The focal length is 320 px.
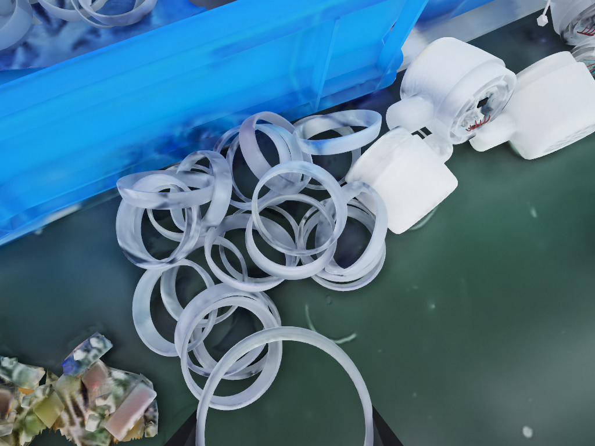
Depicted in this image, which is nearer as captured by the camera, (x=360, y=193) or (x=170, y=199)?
(x=170, y=199)

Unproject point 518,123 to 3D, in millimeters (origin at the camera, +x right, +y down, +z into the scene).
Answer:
(160, -72, 230)

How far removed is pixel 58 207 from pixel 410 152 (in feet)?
0.839

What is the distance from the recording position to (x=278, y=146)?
21.7 centimetres

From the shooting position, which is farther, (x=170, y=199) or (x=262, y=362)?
(x=262, y=362)

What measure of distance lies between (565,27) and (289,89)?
23.6 centimetres

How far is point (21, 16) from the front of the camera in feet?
0.846

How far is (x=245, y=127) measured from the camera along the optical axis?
0.679 feet

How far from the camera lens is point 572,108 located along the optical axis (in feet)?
0.683

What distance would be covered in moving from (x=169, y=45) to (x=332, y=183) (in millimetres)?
105

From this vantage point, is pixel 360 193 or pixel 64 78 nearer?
pixel 64 78

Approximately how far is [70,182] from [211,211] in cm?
10.9

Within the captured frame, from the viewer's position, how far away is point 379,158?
0.203m

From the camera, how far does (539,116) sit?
21.8 cm

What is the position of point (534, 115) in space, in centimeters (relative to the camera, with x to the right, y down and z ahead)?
(16.4, -7.4, 22.0)

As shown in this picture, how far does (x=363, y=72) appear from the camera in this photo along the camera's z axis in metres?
0.246

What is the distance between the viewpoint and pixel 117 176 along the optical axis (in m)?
0.246
